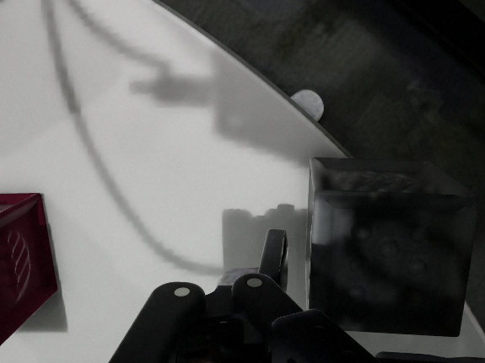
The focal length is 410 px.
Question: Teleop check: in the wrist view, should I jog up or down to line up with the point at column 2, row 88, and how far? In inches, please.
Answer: up by 2.3

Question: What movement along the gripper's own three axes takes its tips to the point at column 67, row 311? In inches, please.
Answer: left by 6.1, down by 2.3, forward by 1.2

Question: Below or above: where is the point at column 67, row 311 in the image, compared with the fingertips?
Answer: Below

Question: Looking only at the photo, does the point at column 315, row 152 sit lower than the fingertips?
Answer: No

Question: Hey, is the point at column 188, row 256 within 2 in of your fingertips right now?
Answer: No

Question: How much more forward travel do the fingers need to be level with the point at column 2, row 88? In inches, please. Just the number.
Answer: 1.3

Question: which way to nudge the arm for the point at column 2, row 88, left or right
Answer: left

